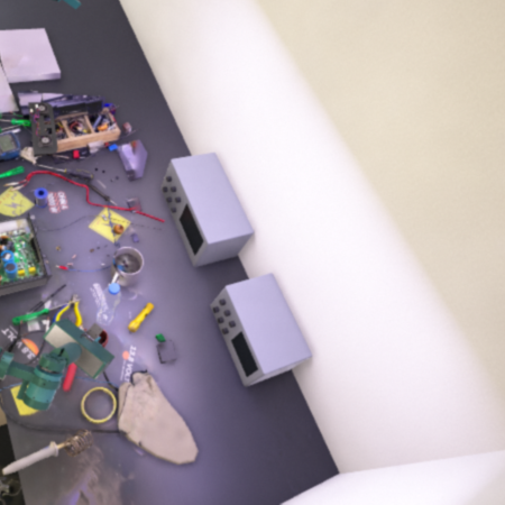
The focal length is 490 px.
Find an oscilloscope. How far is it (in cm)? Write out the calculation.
Pixel: (195, 180)
Edge pixels: (185, 157), (227, 257)
Apparent span = sqrt((227 - 185)^2 + (257 - 157)^2) = 108 px
Real span ≈ 34.4 cm
Depth = focal length * real span / apparent span = 490 * 34.4 / 108 = 156.1 cm
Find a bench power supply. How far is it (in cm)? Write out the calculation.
Pixel: (263, 311)
Edge pixels: (240, 281), (279, 373)
Apparent span = sqrt((279 - 240)^2 + (373 - 281)^2) = 100 px
Real span ≈ 26.8 cm
Depth = focal length * real span / apparent span = 490 * 26.8 / 100 = 131.3 cm
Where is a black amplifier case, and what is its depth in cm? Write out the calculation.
Pixel: (5, 257)
Edge pixels: (0, 219), (19, 290)
Apparent span = sqrt((19 - 0)^2 + (290 - 219)^2) = 73 px
Real span ≈ 21.4 cm
Depth = focal length * real span / apparent span = 490 * 21.4 / 73 = 143.6 cm
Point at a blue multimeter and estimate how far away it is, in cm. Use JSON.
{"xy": [5, 145], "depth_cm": 153.4}
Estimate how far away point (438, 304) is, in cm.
93.6
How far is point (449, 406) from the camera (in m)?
0.963
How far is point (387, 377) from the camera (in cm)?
110.2
